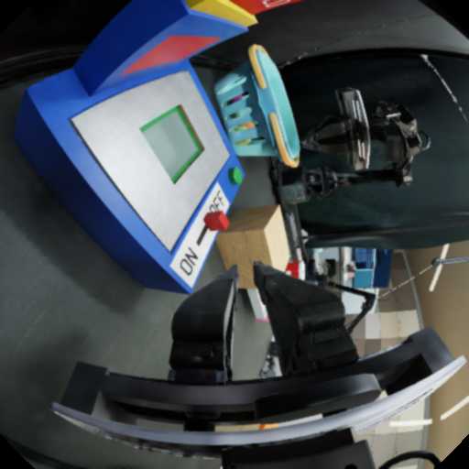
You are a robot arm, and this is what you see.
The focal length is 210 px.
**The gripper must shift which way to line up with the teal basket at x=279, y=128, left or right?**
I'm going with right.

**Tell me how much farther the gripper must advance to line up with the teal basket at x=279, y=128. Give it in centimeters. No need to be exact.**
Still 27 centimetres.

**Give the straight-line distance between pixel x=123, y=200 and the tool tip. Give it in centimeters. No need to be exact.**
I estimate 10 centimetres.

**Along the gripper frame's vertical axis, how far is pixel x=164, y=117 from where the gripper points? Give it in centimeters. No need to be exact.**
Move 11 centimetres up.

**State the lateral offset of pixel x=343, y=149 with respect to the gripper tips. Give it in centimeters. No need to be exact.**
18 centimetres right.

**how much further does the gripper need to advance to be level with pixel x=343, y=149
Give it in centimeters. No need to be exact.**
21 centimetres in the pointing direction.

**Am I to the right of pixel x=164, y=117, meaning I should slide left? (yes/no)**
Yes

